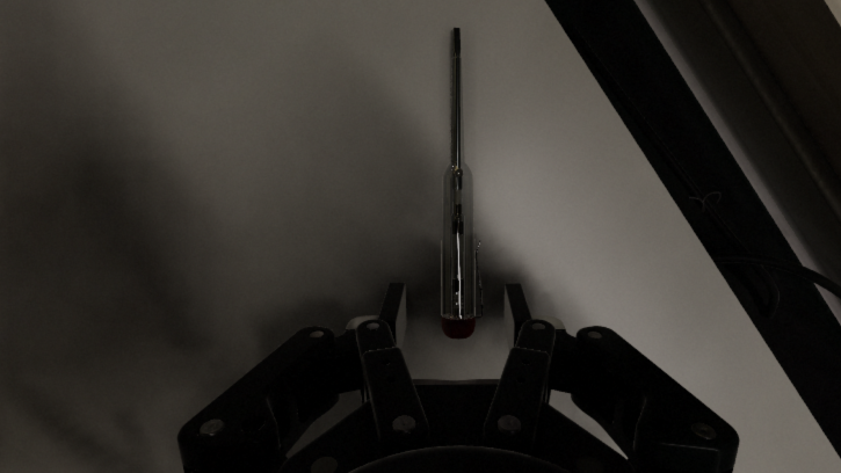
To touch the point at (725,52), the robot must shift its gripper 0.186 metres to the right, 0.116 metres up and 0.143 metres forward.
The distance from the camera to the point at (401,67) is 0.217 metres.
Taken left-right from the claw, the point at (89,245) is located 0.172 metres to the left.
Aligning the claw with the point at (401,67) in the gripper's own frame takes 0.025 metres to the left and 0.103 metres up.
